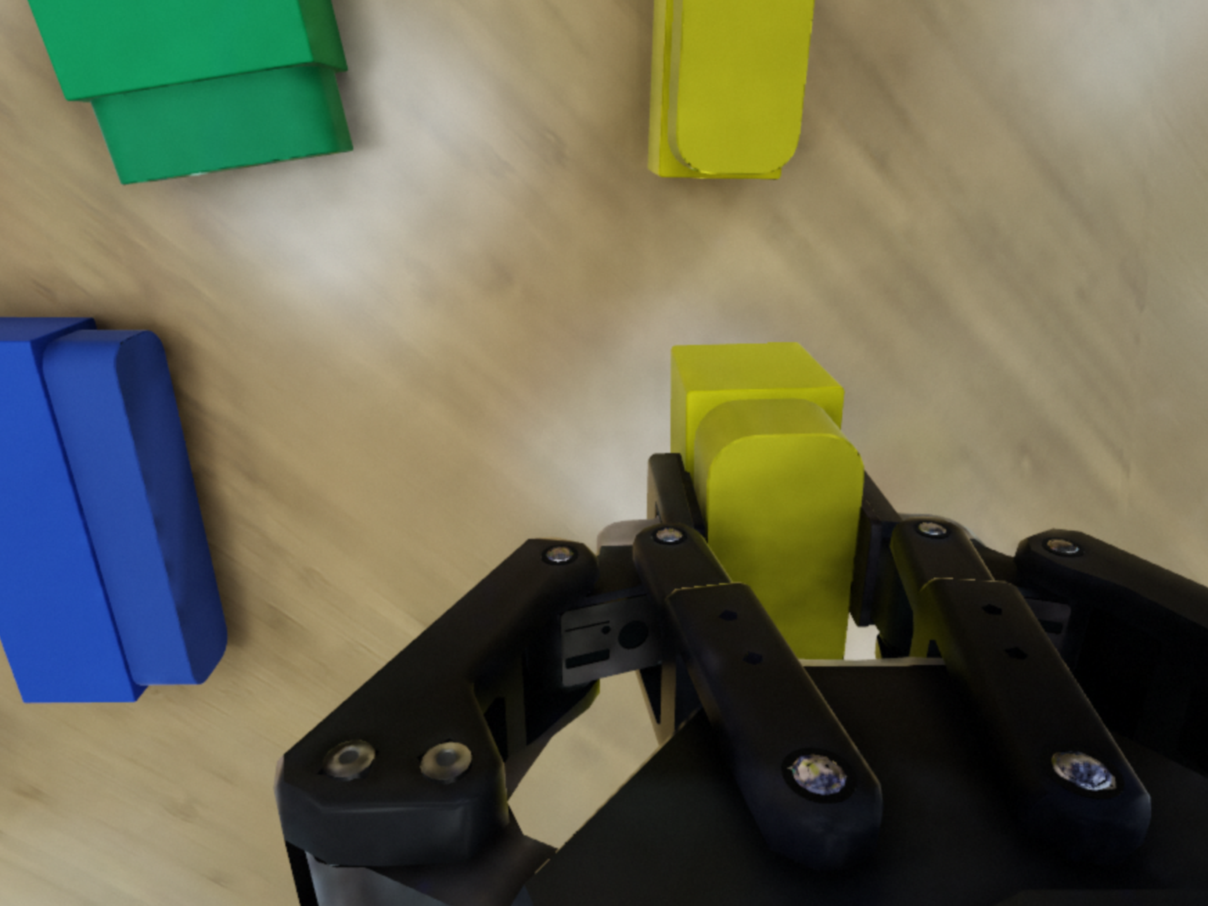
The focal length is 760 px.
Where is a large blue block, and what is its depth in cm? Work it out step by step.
Location: (112, 545)
Edge pixels: (19, 317), (124, 702)
Span in the image = sqrt((124 - 19)^2 + (702 - 317)^2) = 399 px
Physical span ≈ 13.0 cm
Depth = focal length * physical span / span in the image = 760 * 13.0 / 399 = 24.8 cm
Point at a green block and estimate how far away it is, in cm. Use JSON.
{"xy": [207, 90], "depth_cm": 19.1}
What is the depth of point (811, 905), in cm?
6.6
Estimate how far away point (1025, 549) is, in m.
0.12
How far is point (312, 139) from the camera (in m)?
0.20
